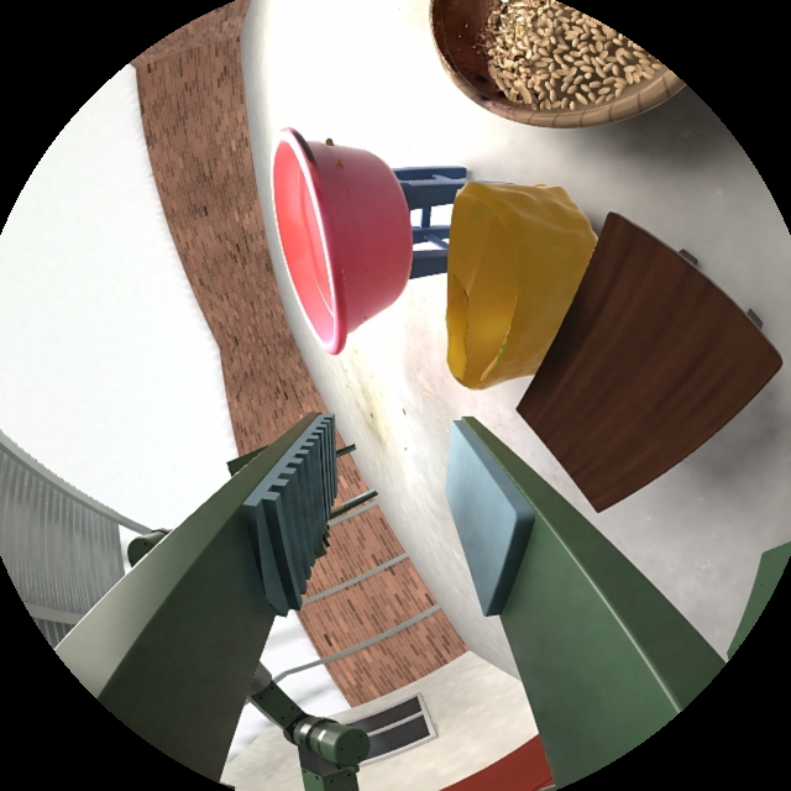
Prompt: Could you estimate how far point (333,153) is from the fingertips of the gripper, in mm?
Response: Approximately 394 mm

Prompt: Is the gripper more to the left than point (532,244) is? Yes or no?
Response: Yes

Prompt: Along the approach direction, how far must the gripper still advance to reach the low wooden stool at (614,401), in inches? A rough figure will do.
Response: Approximately 8 in

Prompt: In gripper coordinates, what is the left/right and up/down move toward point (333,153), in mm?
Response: Left by 76 mm, up by 281 mm

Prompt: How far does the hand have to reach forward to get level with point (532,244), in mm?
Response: Approximately 214 mm

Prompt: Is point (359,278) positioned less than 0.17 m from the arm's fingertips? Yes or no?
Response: No

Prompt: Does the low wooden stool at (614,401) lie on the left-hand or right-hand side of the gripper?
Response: Right

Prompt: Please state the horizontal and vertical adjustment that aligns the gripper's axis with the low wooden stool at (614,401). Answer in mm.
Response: Right by 261 mm, down by 30 mm

